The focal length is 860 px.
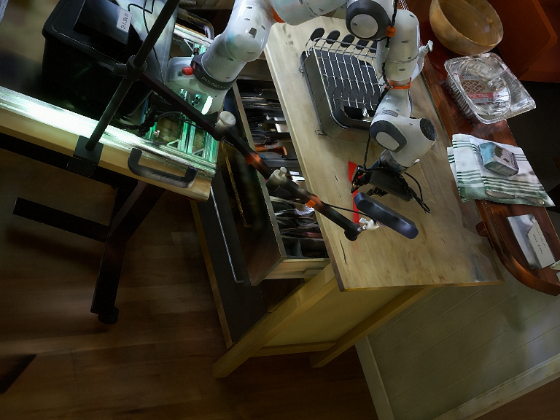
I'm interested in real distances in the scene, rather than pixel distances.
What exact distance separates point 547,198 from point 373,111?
68.0 centimetres

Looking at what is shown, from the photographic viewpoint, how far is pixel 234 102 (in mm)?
2730

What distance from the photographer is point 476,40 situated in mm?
3125

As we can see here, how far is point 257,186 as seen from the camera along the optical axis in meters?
2.606

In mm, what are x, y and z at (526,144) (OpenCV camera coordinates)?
(1208, -320, 4247)

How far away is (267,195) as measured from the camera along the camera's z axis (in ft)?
8.482

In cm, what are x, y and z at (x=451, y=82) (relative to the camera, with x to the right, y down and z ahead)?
(58.0, -43.2, 292.3)

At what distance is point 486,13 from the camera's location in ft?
10.258

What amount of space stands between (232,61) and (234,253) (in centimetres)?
95.9

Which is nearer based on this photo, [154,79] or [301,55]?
[154,79]

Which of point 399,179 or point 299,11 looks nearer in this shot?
point 299,11

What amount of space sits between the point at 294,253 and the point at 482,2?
46.88 inches

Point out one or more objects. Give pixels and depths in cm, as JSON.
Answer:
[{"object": "foil pan", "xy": [483, 99], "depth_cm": 299.8}, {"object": "wooden bowl", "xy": [454, 22], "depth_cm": 314.7}, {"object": "dish drying rack", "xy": [324, 107], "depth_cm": 270.2}]

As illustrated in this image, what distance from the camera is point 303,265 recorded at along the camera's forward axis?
103.37 inches

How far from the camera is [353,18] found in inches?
82.64

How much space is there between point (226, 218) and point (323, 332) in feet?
1.812

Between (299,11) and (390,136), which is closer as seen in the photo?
(299,11)

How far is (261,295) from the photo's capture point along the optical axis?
2952mm
